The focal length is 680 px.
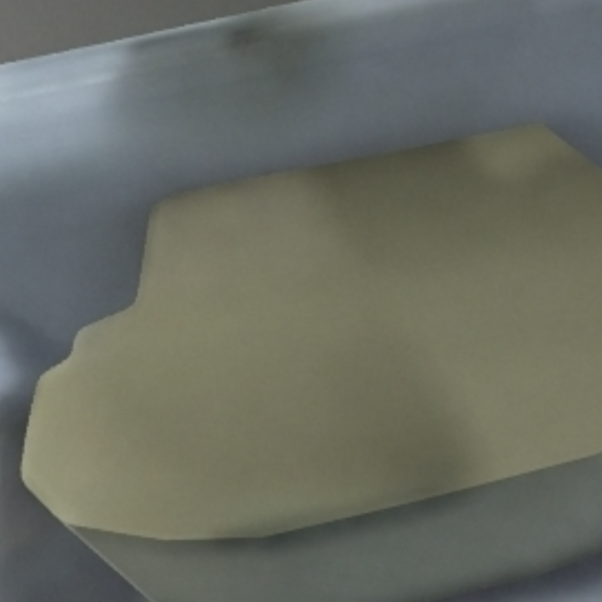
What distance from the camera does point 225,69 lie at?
0.135 metres

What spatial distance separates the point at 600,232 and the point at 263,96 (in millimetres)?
67

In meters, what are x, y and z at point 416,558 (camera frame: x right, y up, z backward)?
(0.020, -0.046, -0.117)

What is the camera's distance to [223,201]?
0.145 m

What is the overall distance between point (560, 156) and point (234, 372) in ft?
0.249

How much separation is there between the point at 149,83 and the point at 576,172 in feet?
0.268

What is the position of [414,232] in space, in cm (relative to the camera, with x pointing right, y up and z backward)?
(2.1, 1.2, -13.2)

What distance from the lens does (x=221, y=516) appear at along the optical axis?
0.099m

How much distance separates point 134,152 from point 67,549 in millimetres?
95

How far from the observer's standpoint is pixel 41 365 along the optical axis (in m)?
0.175

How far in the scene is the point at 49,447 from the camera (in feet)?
0.360

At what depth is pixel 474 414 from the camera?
0.106 metres

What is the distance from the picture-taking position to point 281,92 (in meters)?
0.138

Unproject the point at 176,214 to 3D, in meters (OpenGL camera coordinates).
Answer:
(-0.026, 0.017, -0.144)

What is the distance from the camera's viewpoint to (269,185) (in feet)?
0.478

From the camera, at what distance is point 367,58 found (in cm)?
13.6
